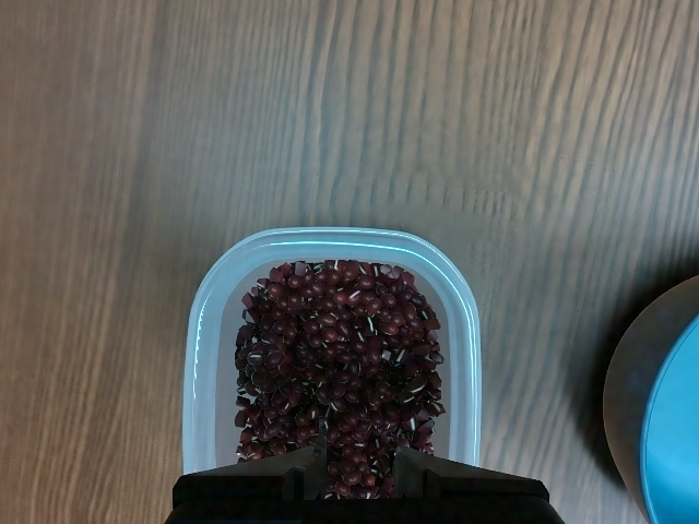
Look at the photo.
The image puts point x=330, y=218 at a depth of 24.8 centimetres.
From the viewpoint of this photo, point x=455, y=8 is 24.0 centimetres away.
Relative to the camera, point x=501, y=317 sits at a depth of 25.1 centimetres.
From the lens, point x=517, y=183 is about 24.6 centimetres away.
Relative to the camera, point x=640, y=28 sits at a depth of 24.0 centimetres.
Point x=90, y=40 appears at a camera distance of 24.3 centimetres.
